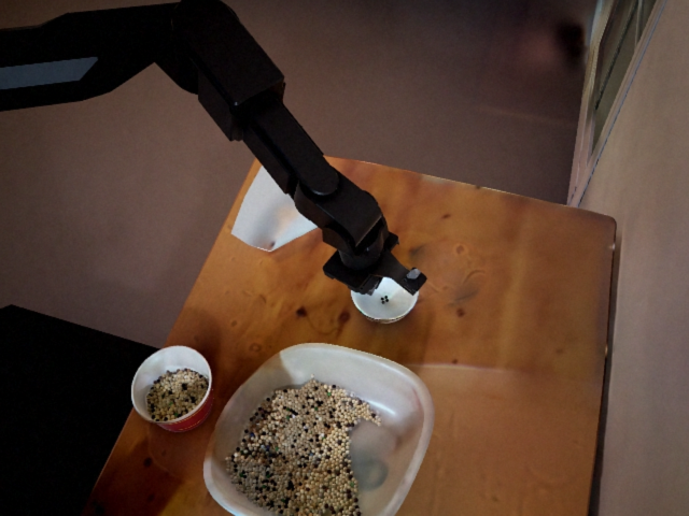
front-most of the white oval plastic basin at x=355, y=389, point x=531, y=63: The white oval plastic basin at x=355, y=389
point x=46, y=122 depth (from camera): 8.0 feet
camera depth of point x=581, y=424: 3.4 feet
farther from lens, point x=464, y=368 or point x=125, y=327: Point x=125, y=327
